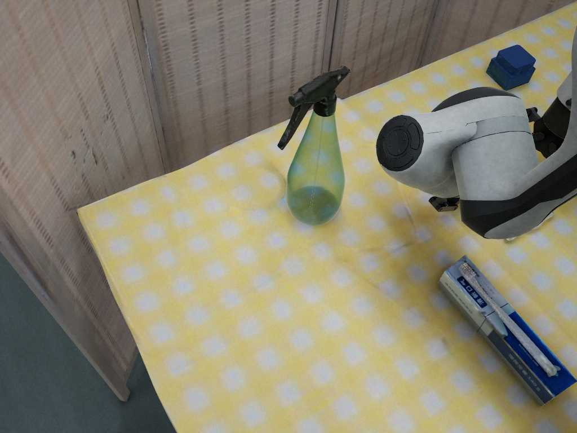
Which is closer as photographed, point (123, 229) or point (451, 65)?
point (123, 229)

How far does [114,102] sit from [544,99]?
860 mm

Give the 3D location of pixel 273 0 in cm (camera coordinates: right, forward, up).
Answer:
(-3.4, 124.6, 48.6)

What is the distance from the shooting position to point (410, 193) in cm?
98.0

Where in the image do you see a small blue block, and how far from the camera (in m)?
[520, 62], 1.110 m

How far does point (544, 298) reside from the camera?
34.36 inches

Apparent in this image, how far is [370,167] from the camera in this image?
3.311 feet

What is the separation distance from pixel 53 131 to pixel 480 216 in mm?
659

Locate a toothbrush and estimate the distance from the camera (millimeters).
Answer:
[466,272], 827 millimeters

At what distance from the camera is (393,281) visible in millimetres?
877

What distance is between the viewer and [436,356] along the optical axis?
31.91 inches

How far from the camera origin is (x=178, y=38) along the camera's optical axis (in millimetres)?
1177

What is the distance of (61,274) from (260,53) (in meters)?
0.69

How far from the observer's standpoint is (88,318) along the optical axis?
45.67 inches

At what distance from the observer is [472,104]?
65.5 centimetres

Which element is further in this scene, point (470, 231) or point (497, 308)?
point (470, 231)

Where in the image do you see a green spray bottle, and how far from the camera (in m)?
(322, 184), 0.840 m

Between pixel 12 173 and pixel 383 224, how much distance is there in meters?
0.58

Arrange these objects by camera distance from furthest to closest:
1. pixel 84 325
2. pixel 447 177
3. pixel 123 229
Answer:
pixel 84 325 > pixel 123 229 > pixel 447 177

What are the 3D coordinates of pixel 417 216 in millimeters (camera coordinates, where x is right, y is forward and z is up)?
(222, 952, 0)
